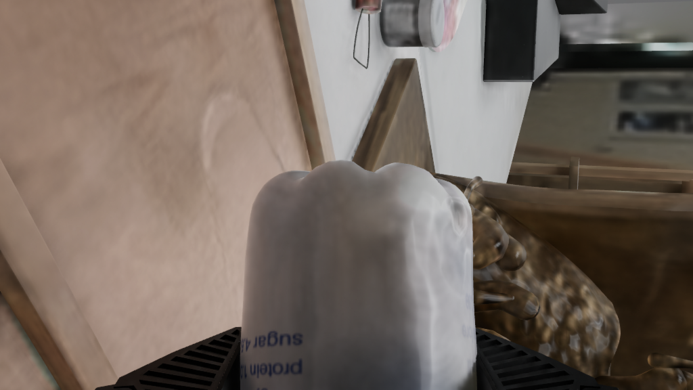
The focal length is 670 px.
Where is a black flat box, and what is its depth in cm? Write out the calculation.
Position in the image: (506, 47)
Endpoints: (484, 40), (524, 41)
Span in pixels = √((524 − 484)² + (41 − 40)²) = 40 px
Physical span ≈ 7.2 cm
Distance from the camera = focal length × physical span / span in pixels = 670 × 7.2 / 40 = 120.6 cm
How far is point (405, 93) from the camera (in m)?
0.709
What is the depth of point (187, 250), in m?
0.393
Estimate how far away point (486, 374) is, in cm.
16.1
